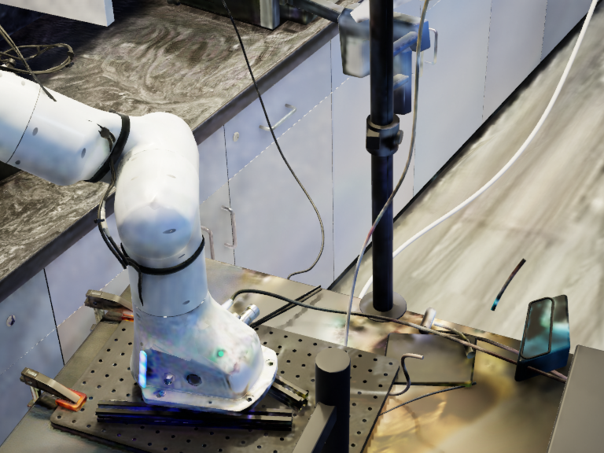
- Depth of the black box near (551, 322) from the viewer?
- around 6.1ft
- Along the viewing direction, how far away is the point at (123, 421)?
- around 5.6ft
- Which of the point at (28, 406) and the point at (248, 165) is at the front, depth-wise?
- the point at (28, 406)
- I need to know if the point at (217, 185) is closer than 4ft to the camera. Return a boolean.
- false
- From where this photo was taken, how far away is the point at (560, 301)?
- around 6.2ft
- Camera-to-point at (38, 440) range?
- around 5.6ft
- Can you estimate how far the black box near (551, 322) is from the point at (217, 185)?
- around 2.8ft
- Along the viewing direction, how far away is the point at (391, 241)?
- around 6.1ft
